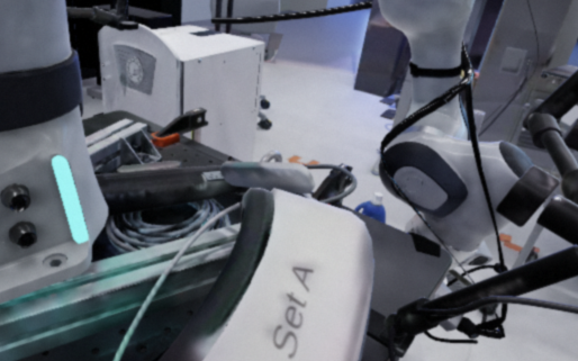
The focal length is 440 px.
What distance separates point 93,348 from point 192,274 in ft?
0.30

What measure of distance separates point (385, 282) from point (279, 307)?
244 millimetres

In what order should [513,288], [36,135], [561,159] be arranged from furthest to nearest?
[561,159], [513,288], [36,135]

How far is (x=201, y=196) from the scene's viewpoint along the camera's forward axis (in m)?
0.47

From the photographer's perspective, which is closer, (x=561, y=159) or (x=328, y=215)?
(x=328, y=215)

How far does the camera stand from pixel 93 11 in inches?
26.43

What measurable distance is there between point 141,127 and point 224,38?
559mm

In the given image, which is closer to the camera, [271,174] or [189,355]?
[189,355]

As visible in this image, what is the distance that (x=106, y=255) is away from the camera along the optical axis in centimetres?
40.7

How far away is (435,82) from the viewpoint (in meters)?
0.62

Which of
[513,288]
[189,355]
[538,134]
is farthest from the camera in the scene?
[538,134]

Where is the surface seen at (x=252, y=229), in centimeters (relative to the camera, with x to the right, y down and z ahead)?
(-2.3, 3.1, 27.0)

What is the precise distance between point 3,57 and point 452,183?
0.48 m

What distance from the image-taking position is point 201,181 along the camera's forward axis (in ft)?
1.53

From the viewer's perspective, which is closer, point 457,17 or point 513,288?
point 513,288

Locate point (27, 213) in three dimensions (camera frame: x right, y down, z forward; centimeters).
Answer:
(-18.0, 2.2, 28.3)

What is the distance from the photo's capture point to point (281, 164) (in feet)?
1.08

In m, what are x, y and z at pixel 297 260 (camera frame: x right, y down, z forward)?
(0.004, 0.046, 0.255)

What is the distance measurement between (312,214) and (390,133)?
300mm

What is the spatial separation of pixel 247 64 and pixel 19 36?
814mm

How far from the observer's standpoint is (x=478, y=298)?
1.059 feet

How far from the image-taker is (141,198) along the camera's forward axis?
0.43 meters

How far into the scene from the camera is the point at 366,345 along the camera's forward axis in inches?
14.82
